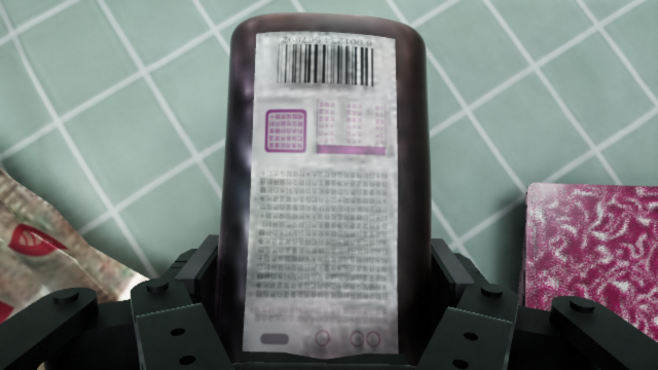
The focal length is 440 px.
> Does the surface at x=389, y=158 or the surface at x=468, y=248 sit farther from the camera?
surface at x=468, y=248
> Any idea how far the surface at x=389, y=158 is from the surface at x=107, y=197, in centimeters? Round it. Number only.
14
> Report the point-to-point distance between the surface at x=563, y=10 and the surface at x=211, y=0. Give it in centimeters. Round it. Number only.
17
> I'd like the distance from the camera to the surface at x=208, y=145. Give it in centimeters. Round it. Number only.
20
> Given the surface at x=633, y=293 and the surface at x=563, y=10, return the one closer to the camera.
surface at x=633, y=293
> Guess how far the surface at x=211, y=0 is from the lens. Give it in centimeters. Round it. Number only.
21
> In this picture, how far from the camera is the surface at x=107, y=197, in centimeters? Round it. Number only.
20
